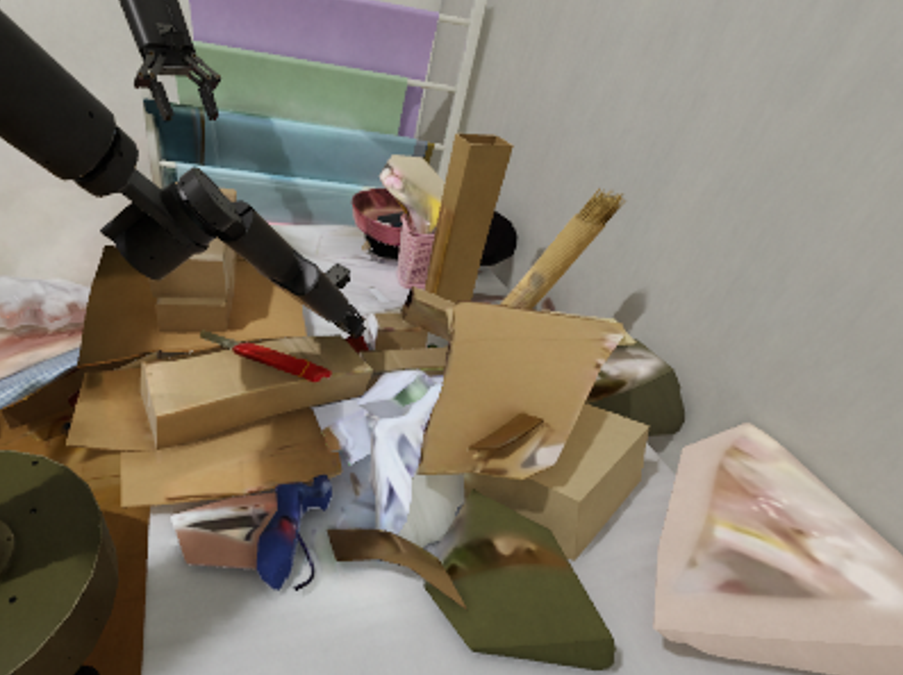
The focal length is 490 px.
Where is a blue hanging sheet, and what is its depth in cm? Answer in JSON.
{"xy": [358, 155], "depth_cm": 135.3}
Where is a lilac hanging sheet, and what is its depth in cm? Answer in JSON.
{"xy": [330, 37], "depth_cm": 119.0}
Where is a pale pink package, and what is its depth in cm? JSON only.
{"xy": [776, 589], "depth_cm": 48.7}
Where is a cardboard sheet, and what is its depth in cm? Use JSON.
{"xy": [535, 369], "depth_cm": 59.8}
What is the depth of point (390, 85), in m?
1.250
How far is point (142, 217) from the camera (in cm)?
44.0
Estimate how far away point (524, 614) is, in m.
0.463
